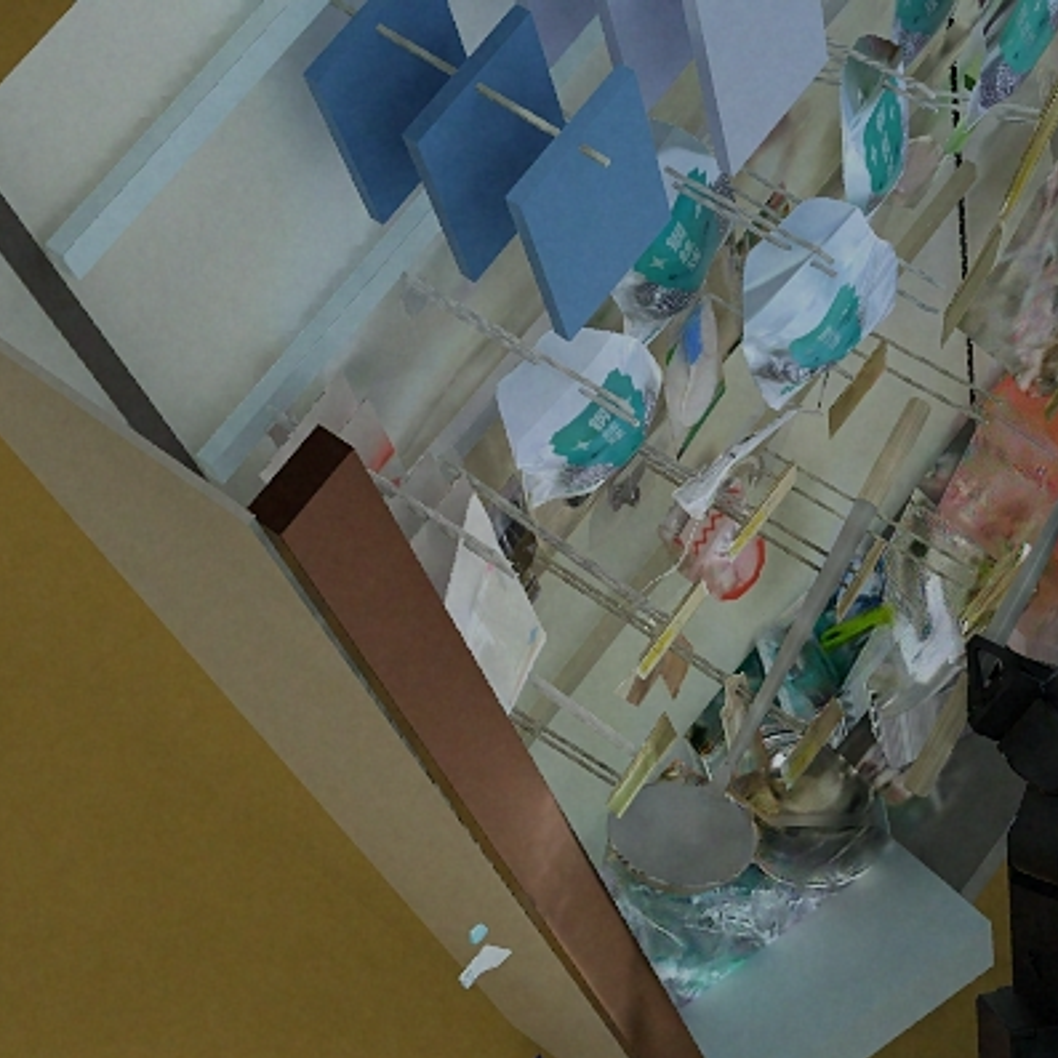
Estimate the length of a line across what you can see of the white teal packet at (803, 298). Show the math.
Physical span ≈ 12.6 cm
Edge pixels: (744, 354), (873, 232)
Apparent span = √((873 - 744)² + (354 - 232)²) = 178 px
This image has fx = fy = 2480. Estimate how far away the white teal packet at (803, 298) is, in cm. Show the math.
Depth = focal length · physical span / apparent span = 2480 · 12.6 / 178 = 175.6 cm
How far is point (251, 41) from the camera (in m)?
1.491
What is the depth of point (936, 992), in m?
2.914
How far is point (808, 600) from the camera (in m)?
2.169
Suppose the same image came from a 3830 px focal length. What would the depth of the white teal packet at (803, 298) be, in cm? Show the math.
Depth = focal length · physical span / apparent span = 3830 · 12.6 / 178 = 271.1 cm
